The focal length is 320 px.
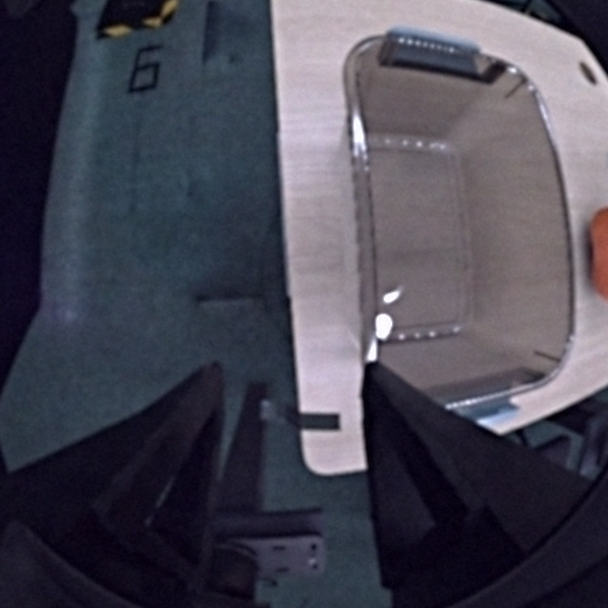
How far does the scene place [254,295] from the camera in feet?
2.843

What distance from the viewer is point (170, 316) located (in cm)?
85.3

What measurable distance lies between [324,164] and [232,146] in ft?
2.218

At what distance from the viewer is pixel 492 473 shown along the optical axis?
1.52 inches

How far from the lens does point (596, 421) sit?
13.09 inches

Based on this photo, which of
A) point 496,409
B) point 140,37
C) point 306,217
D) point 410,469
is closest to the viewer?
point 410,469

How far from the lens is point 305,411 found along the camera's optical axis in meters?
0.294

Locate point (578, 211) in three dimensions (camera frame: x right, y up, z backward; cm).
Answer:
(36.6, 10.6, -30.7)

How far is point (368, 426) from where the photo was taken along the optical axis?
3.46 inches

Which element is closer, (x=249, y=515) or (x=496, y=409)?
(x=496, y=409)

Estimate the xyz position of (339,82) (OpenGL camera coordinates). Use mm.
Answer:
(39, 225, -275)

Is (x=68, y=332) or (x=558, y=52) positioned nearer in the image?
(x=558, y=52)

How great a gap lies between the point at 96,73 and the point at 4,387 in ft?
3.989

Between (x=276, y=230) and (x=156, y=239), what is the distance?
345 mm

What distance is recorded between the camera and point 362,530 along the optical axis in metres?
0.948

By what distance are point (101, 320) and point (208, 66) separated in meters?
0.871

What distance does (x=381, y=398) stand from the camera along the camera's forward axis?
74 mm

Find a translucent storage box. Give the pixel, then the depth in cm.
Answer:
(484, 168), 24.7 cm
